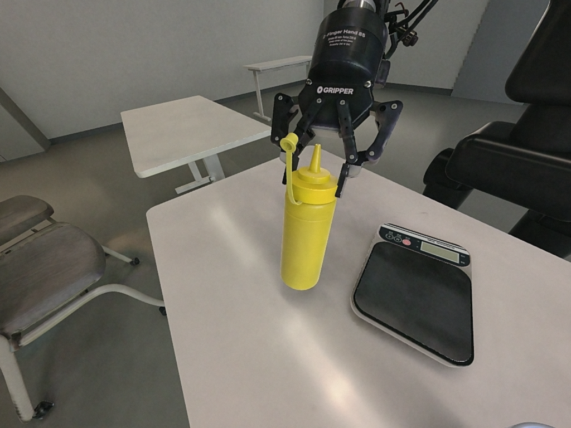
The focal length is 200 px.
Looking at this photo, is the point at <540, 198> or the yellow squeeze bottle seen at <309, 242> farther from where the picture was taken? The point at <540, 198>.
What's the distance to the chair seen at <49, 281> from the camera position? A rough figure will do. 0.75m.
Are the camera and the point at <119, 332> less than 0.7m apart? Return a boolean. False
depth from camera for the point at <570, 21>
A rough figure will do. 0.31m.
